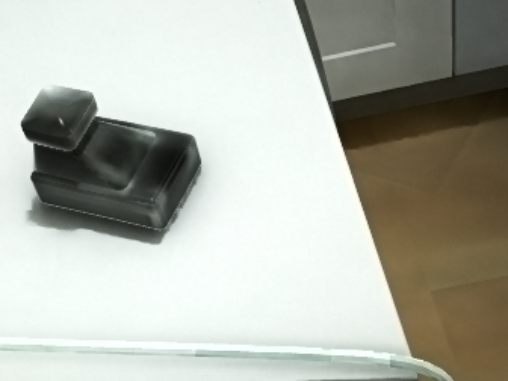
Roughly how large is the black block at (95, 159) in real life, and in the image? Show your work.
Actual span ≈ 10.7 cm
Edges: (21, 128), (182, 196)
Span in the image = √((182 - 21)² + (196 - 128)²) = 175 px
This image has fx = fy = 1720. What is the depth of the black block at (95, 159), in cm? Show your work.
Distance from the camera = focal length × actual span / span in the image = 1720 × 10.7 / 175 = 105.2 cm
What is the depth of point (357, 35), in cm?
219.0
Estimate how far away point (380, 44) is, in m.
2.207
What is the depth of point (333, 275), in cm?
100.6
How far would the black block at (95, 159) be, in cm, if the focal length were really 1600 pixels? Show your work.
Distance from the camera = focal length × actual span / span in the image = 1600 × 10.7 / 175 = 97.8 cm
